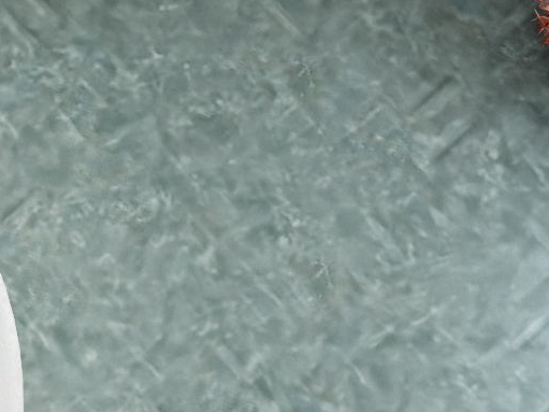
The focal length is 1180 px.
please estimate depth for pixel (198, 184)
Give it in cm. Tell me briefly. The depth of pixel (198, 184) is 32.3 cm.
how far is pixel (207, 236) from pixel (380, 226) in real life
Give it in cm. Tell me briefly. distance from pixel (380, 226) to pixel (207, 236) is roughly 4.7 cm
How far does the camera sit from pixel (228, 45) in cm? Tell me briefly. The estimated depth of pixel (228, 45) from the camera is 32.8 cm.
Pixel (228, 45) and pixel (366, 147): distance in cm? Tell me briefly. The distance separating pixel (228, 45) and pixel (366, 147) is roughly 4.8 cm.
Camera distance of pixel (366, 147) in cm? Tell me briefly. The camera is separated from pixel (366, 147) by 32.8 cm.
